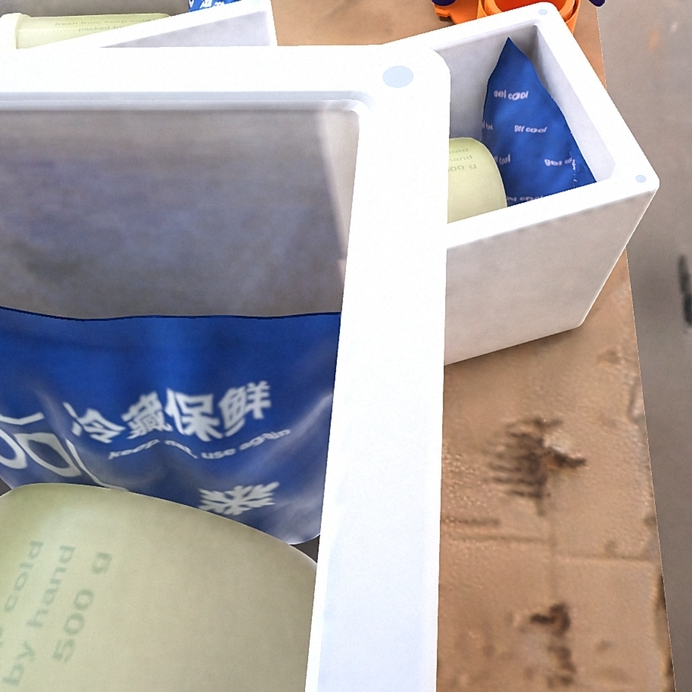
Question: How far is the spot at <482, 190> beyond the spot at <235, 335> as seen from the camera, in centimetres? Number only.
Answer: 29.8

Question: What's the depth of the spot at <12, 242> in this frame, in centimetres? Number only.
Answer: 17.2

Question: Is the distance from the camera to the spot at <304, 411> greater than the distance to the spot at <621, 131>? (Y/N)
Answer: N

Question: From the camera's point of view, is the spot at <356, 599> more than 5.8 cm away? (Y/N)
Answer: Y

Question: Q: distance between the spot at <621, 131> and the spot at <235, 335>, in centimetres? Number only.
Answer: 32.5

Question: What's the depth of the spot at <241, 618> in this frame, in centimetres? Number only.
Answer: 14.2

